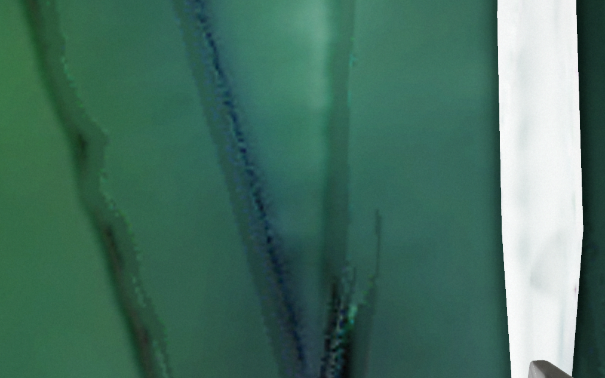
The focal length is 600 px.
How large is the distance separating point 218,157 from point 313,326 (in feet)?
0.192

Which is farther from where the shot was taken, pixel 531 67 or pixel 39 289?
pixel 39 289

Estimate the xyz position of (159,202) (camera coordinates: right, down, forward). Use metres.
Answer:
(-0.043, 0.004, 0.181)

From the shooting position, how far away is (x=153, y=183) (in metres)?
0.181

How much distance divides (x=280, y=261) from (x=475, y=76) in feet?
0.265

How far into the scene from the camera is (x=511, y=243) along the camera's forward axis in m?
0.167

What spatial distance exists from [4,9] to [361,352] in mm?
148

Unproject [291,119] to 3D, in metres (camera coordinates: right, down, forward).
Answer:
(-0.003, -0.021, 0.179)

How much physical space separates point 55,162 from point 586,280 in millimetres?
164

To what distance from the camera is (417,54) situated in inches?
6.95

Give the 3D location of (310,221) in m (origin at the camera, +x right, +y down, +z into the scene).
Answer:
(0.003, 0.010, 0.179)

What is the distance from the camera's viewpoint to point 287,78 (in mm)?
178

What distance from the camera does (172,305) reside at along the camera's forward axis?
0.597 ft

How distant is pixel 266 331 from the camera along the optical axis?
181mm

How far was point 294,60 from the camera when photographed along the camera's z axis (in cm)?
17.8

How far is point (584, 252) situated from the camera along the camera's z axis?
176 mm

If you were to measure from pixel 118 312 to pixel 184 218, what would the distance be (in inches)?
1.37

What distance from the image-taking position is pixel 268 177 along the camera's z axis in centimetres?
18.0

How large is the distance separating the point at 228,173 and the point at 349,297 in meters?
0.052
